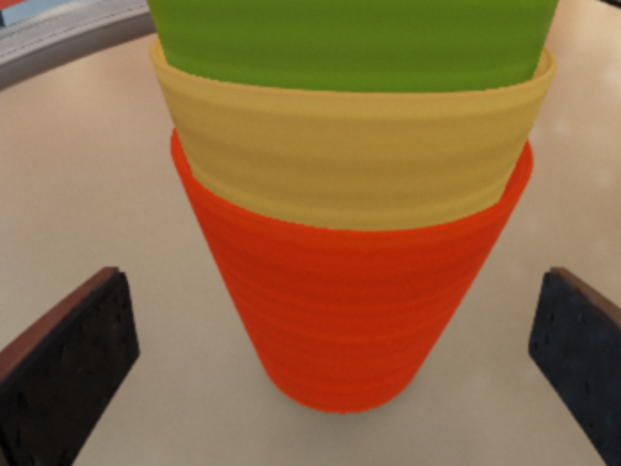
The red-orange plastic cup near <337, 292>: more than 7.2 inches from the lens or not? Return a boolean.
false

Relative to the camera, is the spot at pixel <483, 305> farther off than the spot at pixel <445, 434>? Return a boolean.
true

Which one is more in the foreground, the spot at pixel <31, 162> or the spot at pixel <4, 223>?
the spot at pixel <4, 223>

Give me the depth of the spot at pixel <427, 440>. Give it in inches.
5 inches

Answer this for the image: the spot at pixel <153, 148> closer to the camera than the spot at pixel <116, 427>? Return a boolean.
false

